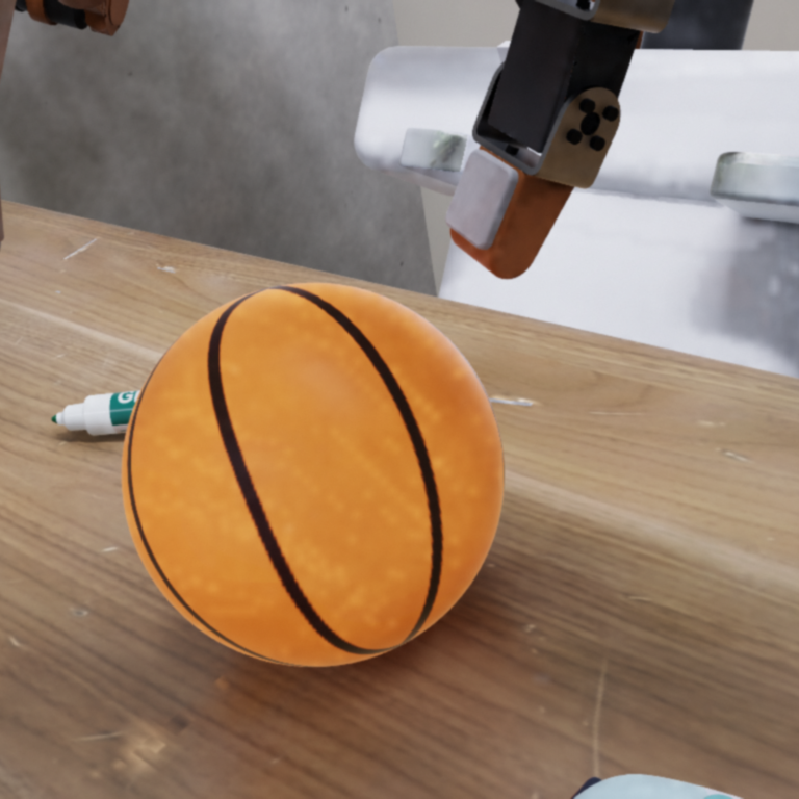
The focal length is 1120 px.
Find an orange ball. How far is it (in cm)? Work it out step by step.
Pixel: (275, 540)
Opposite edges: (313, 282), (313, 666)
Apparent size = 666 - 282 = 384 px
Actual size: about 10.8 cm
Depth = focal length * actual size / apparent size = 1120 * 10.8 / 384 = 31.5 cm
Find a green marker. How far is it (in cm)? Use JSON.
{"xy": [98, 415], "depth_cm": 49.6}
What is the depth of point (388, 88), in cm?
91.7
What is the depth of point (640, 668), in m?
0.329
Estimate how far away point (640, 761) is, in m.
0.301
